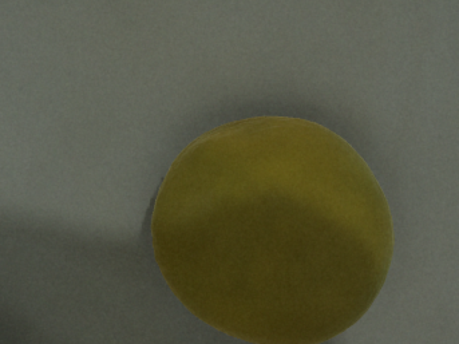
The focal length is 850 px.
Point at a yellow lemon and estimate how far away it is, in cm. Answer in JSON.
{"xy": [317, 242], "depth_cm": 22.6}
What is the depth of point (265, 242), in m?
0.224
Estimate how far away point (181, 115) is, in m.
0.270
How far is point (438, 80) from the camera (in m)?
0.263
